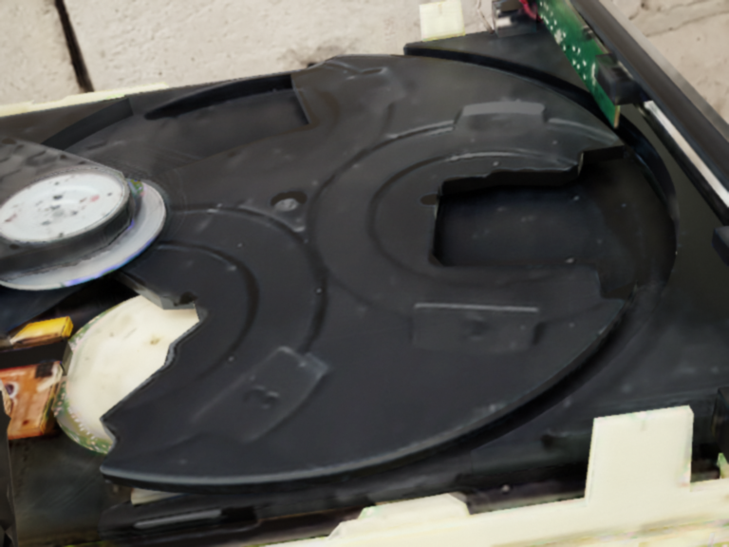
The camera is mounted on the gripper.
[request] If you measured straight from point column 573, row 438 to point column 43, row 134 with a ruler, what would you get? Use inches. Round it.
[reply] Roughly 10 inches.
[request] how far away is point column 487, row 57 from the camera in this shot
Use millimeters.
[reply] Around 377 millimeters.
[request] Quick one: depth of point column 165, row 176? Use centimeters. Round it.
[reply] Around 32 centimeters.
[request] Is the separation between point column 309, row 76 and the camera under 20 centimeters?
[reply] no
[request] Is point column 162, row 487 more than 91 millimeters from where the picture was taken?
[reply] yes
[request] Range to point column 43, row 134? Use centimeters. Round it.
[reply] Maybe 37 centimeters.
